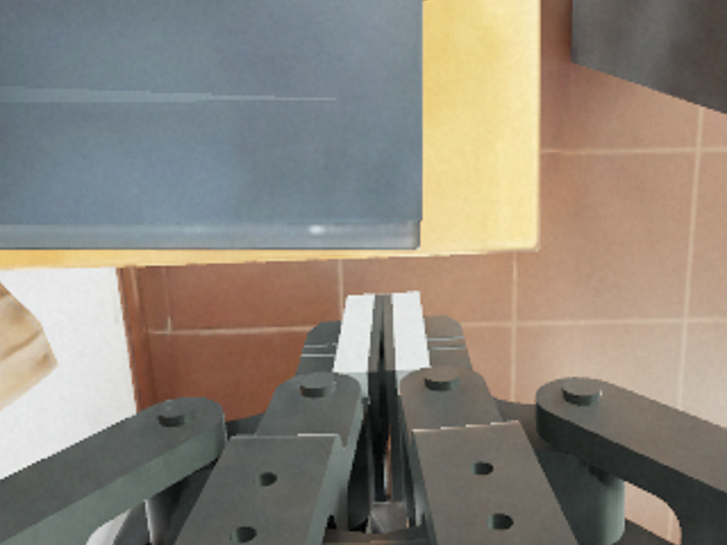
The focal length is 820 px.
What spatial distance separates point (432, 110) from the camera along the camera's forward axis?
0.455m

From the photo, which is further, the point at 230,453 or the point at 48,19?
the point at 48,19

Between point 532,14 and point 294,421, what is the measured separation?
38.0 centimetres

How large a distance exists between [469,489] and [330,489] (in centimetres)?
1.6

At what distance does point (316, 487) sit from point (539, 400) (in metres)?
0.037

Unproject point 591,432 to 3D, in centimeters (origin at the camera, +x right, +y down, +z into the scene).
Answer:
(2.8, 1.9, 10.0)

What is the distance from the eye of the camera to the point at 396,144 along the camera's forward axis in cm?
27.2

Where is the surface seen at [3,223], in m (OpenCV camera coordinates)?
(-0.122, -0.017, 0.285)

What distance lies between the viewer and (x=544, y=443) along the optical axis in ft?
0.352

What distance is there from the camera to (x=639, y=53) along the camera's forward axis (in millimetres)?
856

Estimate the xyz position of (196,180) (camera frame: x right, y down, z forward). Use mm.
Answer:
(-56, -31, 278)

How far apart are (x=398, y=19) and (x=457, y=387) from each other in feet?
0.576

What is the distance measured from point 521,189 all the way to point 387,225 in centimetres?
20.7

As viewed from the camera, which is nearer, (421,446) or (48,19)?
(421,446)

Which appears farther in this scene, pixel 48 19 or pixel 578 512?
pixel 48 19

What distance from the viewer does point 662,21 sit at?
78.1cm

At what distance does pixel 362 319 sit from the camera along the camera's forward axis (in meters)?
0.143

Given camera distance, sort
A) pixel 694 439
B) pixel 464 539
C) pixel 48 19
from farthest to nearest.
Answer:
pixel 48 19
pixel 694 439
pixel 464 539

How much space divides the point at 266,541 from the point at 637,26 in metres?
0.886

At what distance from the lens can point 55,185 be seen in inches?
11.04

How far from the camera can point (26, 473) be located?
10.0 cm

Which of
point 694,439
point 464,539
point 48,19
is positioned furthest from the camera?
point 48,19

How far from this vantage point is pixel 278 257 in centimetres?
48.4
